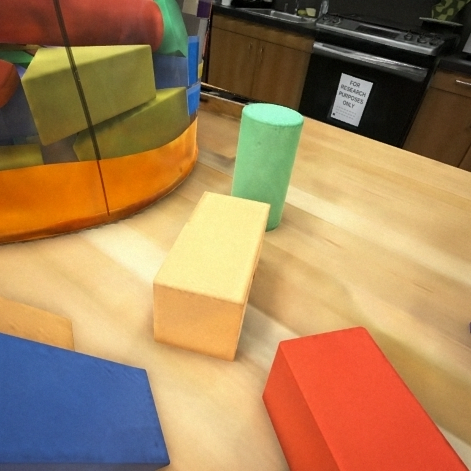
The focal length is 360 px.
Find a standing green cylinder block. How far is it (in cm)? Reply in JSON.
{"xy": [260, 136], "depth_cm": 20.1}
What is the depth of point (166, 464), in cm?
12.2
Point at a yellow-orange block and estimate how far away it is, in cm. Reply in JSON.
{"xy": [194, 291], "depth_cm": 13.9}
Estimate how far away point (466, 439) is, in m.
0.143
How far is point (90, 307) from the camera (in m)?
0.174
